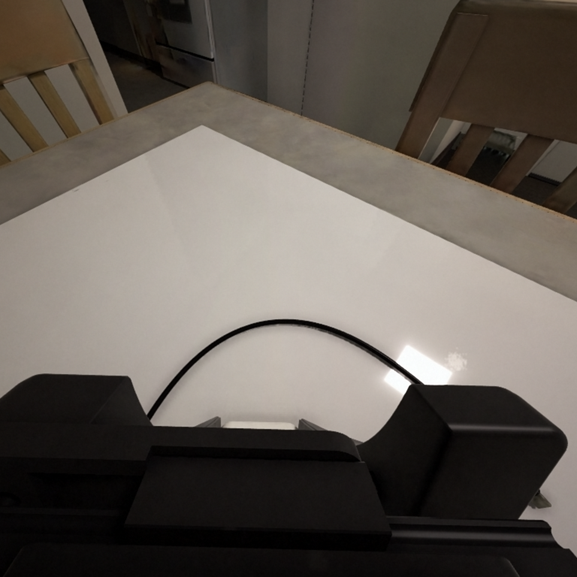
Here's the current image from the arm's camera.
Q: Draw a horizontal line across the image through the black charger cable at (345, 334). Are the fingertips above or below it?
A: below
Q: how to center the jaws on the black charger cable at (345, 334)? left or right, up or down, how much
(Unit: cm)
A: right 6.5, up 2.6
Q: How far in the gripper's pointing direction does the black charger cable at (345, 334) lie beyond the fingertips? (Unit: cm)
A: 5.5
